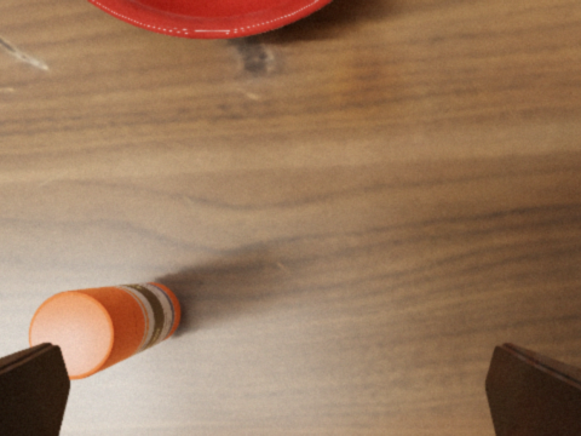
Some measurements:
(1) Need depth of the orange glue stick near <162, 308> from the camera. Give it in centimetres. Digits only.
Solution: 29.9
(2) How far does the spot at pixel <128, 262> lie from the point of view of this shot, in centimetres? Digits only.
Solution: 33.6
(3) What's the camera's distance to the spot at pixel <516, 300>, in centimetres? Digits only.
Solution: 32.8
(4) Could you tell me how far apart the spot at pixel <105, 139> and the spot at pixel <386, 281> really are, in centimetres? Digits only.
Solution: 13.4
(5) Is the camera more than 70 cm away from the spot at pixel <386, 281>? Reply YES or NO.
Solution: NO.
